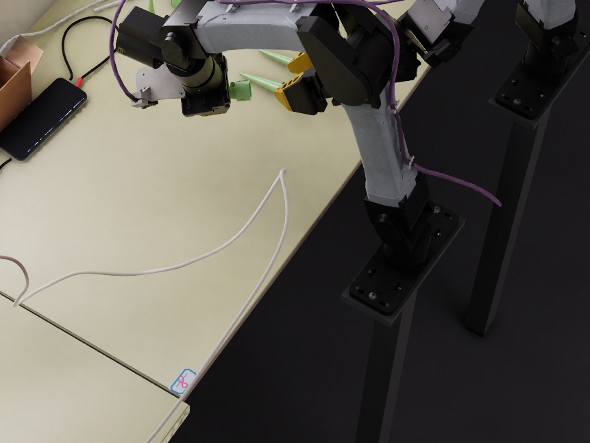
* **the spot at pixel (136, 393) distance from lens:** 2.29 m
* **camera range to the black phone near (29, 126):** 2.52 m
* **depth of the spot at pixel (393, 281):** 2.38 m
* **direct distance the spot at pixel (521, 342)–the black phone near (29, 126):** 1.14 m
* **estimated depth of the spot at pixel (362, 426):** 2.81 m
* **viewer distance to the spot at pixel (521, 342):** 3.23 m
* **straight-line distance the spot at pixel (525, 47) to the spot at pixel (275, 165):** 1.28 m
